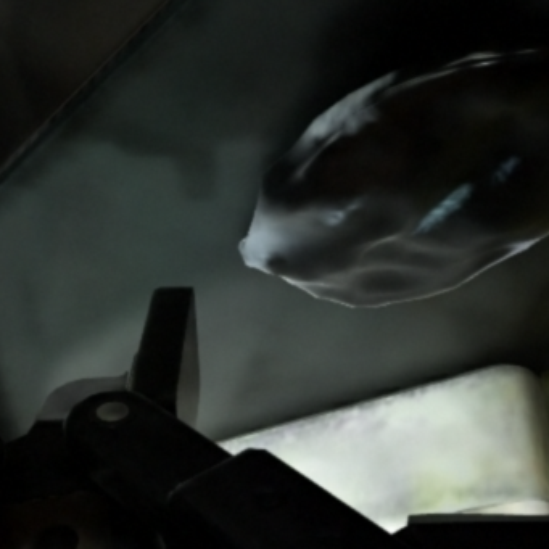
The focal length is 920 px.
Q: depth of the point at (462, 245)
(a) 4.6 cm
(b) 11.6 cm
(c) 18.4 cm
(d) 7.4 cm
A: c
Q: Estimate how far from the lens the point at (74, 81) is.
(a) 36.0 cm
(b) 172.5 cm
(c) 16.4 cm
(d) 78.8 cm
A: c
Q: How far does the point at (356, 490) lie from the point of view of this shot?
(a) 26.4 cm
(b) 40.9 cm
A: a
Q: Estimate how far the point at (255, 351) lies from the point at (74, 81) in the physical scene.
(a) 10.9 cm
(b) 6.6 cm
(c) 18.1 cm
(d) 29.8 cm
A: a
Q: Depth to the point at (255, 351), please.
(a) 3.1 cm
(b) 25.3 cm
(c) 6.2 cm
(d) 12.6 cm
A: b
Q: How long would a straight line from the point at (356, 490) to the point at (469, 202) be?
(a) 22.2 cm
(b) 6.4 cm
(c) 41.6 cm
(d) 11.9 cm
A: d
